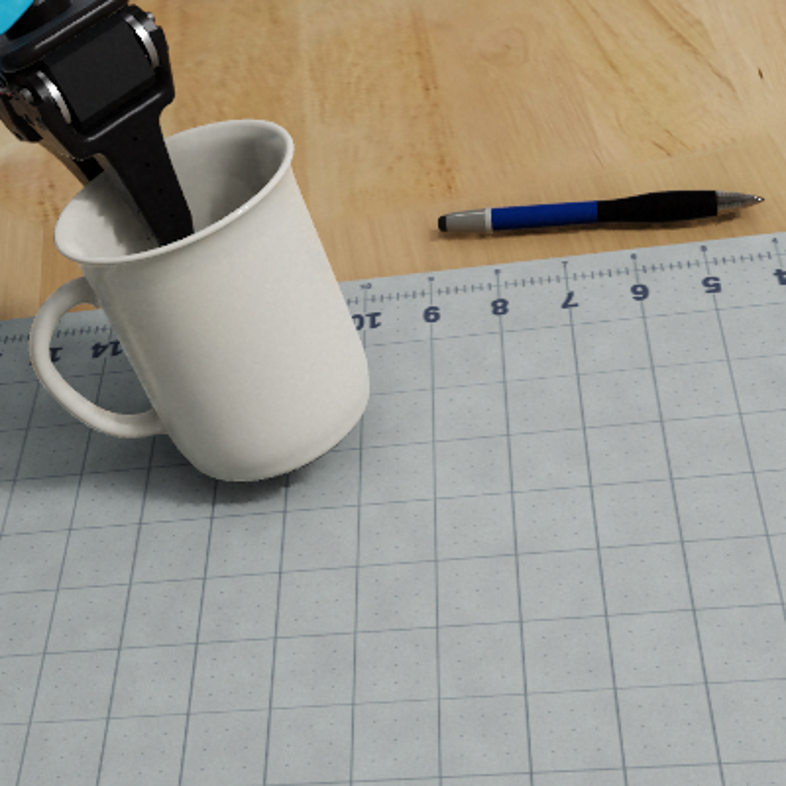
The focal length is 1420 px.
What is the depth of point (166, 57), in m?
0.45
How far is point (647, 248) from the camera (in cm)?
53.4
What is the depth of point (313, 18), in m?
0.70
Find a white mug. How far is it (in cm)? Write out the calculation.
Pixel: (240, 311)
Edge pixels: (34, 371), (332, 269)
Span in pixels = √((332 - 34)² + (371 - 269)²) = 315 px
Real span ≈ 10.1 cm
Depth = focal length × real span / span in pixels = 1420 × 10.1 / 315 = 45.5 cm
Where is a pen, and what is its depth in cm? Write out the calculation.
Pixel: (470, 221)
Edge pixels: (438, 219), (762, 201)
Span in pixels = √((762 - 438)² + (219 - 201)²) = 324 px
Real span ≈ 12.2 cm
Depth = focal length × real span / span in pixels = 1420 × 12.2 / 324 = 53.5 cm
